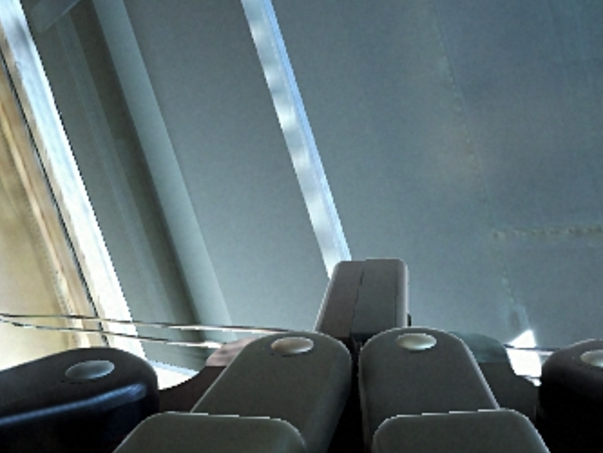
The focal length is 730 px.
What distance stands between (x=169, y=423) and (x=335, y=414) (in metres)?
0.019

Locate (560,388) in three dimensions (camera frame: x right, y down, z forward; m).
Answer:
(0.024, 0.015, 0.065)

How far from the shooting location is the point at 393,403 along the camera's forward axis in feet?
0.207

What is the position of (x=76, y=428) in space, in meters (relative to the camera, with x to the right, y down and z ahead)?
(-0.019, 0.018, 0.068)

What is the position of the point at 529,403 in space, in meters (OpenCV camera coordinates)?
(0.024, 0.018, 0.074)

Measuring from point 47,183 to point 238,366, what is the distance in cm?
51.7

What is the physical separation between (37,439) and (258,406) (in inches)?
0.75

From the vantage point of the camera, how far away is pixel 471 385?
65mm

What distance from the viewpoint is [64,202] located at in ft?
1.727

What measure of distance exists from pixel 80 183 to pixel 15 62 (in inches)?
3.55

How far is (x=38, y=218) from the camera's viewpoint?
0.562 metres

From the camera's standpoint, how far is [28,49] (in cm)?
51.6

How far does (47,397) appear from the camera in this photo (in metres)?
0.069

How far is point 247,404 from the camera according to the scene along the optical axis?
0.065 m

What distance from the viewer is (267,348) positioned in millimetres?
77

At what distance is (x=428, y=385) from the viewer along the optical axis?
0.216ft

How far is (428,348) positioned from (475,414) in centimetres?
2.1

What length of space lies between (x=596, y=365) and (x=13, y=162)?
552 millimetres
